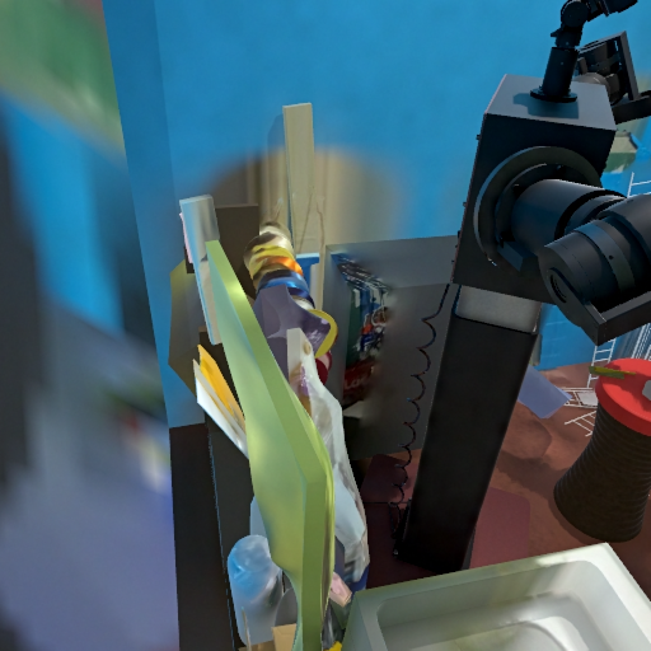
Need depth of the spot at (354,487) from the camera. Measure in metres. Tell me briefly.
0.97 metres or so.
Need depth of the spot at (402,535) from the camera. Measure in metres. Tell me briefly.
1.47 metres or so.
Need depth of the yellow sheet seen at (216,380) from the camera. Measure in metres. Tell me briefly.
0.96 metres or so.
